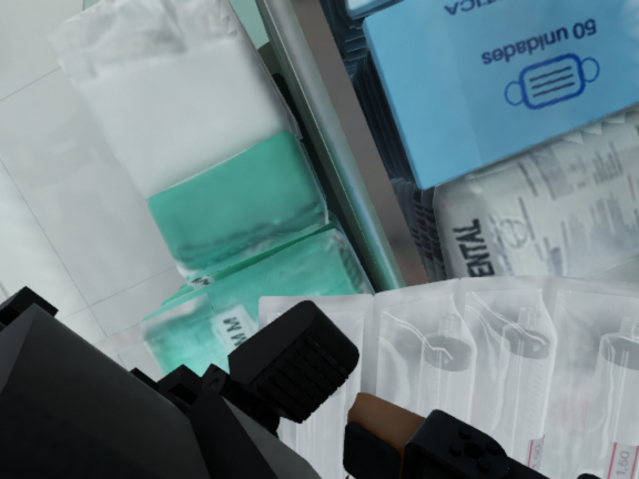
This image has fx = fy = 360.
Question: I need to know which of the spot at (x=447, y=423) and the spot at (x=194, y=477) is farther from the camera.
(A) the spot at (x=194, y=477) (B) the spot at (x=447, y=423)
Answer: B

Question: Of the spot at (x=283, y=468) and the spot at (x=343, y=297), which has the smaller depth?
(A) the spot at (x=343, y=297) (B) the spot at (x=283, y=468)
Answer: B

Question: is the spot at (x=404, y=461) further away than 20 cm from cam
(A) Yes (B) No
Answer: B

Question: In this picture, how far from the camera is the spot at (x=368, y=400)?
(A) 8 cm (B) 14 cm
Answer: B

